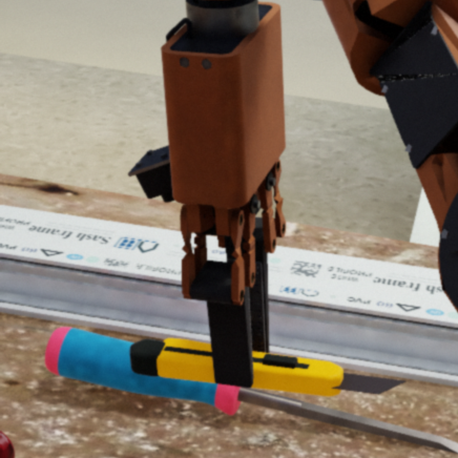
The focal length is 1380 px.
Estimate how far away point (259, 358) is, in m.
0.787
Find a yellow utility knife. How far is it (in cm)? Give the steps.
Pixel: (319, 384)
Opposite edges: (325, 395), (329, 361)
Apparent size = sqrt((329 - 325)**2 + (395 - 361)**2) = 34 px
Actual size ~ 2.0 cm
Depth = focal length * actual size / apparent size = 1380 * 2.0 / 34 = 81.2 cm
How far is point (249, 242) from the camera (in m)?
0.728
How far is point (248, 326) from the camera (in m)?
0.756
